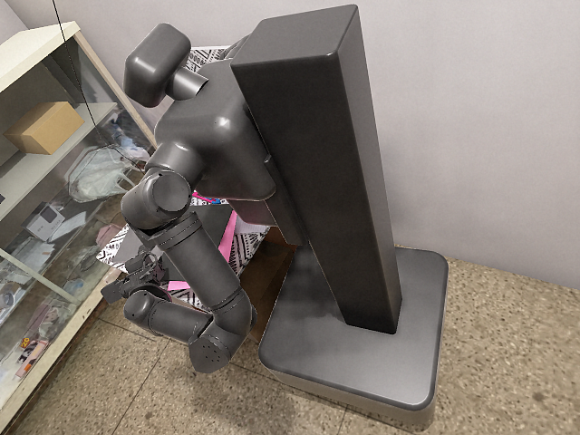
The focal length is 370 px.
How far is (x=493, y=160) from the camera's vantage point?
119.7 centimetres

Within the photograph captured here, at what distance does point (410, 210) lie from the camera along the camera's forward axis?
5.272 feet

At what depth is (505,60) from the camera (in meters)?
0.94

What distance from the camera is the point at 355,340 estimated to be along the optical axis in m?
1.27

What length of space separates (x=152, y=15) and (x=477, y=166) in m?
1.34

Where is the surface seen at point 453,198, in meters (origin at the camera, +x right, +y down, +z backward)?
(0.631, -0.075, -1.417)

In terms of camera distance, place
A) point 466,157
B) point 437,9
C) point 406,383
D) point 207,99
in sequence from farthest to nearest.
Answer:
1. point 466,157
2. point 406,383
3. point 437,9
4. point 207,99

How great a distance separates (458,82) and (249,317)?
871 mm

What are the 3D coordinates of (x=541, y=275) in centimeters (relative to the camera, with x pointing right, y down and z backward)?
(104.1, 24.2, -152.0)

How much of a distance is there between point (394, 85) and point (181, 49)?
70.4 centimetres

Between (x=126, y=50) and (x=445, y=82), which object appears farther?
(x=126, y=50)

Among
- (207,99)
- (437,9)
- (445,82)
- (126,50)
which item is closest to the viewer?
(207,99)

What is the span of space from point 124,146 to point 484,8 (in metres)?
1.96

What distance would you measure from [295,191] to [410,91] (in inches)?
24.37

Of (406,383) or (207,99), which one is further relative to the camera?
(406,383)

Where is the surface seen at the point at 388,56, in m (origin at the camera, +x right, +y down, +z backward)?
(0.293, -0.479, -1.092)

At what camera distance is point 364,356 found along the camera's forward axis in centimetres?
123.2

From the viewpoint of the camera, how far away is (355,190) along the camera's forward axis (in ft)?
2.34

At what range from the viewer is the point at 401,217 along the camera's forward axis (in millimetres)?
1671

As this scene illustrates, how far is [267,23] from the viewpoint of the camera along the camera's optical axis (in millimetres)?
633

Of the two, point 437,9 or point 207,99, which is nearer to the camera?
point 207,99

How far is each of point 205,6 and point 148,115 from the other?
970mm

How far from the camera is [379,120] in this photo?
4.265 ft
